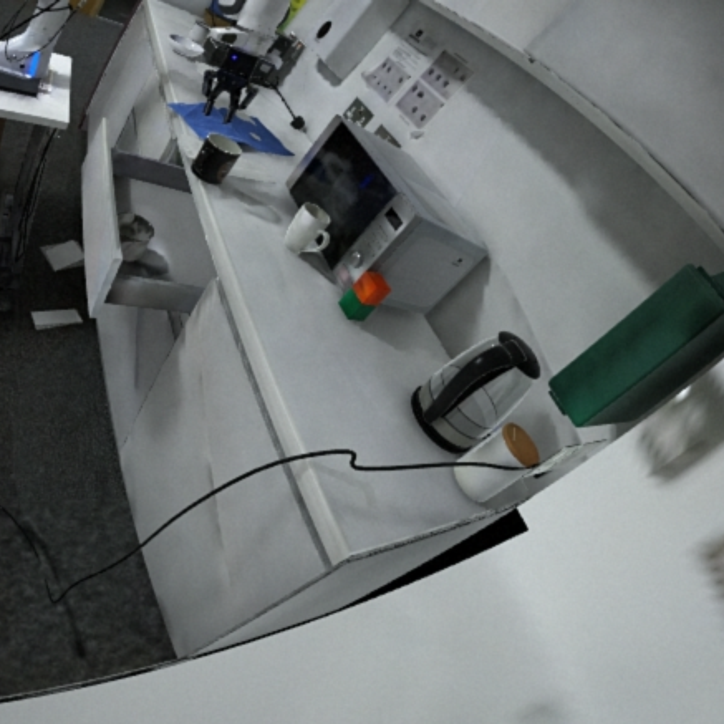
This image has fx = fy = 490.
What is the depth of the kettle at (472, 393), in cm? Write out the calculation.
Actual size ≈ 23.4 cm
Edge pixels: (434, 427), (528, 346)
Size in the image = √((528 − 434)² + (427 − 346)²) = 124 px
Depth = focal length × actual size / size in the image = 490 × 23.4 / 124 = 92.5 cm
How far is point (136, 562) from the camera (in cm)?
125.4
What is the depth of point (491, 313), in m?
1.16
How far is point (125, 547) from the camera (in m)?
1.26
